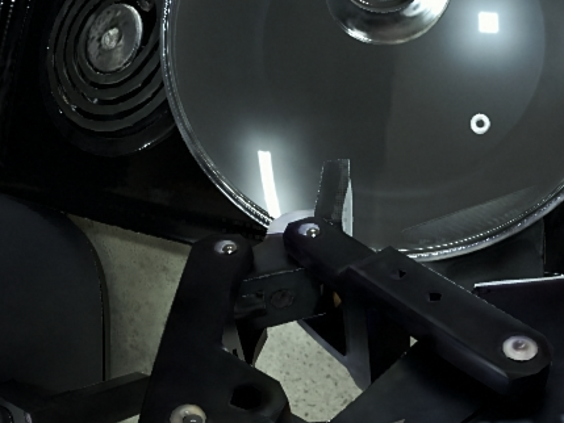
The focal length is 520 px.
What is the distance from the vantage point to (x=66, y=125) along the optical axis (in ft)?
1.342

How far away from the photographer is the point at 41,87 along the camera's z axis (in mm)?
420

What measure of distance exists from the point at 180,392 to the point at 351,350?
0.041 metres

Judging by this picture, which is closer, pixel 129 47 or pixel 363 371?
pixel 363 371

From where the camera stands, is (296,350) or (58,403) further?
(296,350)

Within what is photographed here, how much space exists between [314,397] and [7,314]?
0.242m

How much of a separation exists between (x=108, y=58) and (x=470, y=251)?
30.2 cm

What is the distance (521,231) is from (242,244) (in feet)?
0.559

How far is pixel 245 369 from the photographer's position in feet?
0.270

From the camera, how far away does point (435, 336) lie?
0.078 meters

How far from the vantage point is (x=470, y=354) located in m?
0.073

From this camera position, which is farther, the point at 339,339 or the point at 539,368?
the point at 339,339

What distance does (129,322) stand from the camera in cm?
46.2

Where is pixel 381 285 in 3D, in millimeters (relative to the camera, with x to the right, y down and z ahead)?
(17, 13, 90)

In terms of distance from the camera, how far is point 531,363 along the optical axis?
6.8 centimetres

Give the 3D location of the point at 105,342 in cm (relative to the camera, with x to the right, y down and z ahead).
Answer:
(-16.2, 12.0, 45.4)

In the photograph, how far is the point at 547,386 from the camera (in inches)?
2.81
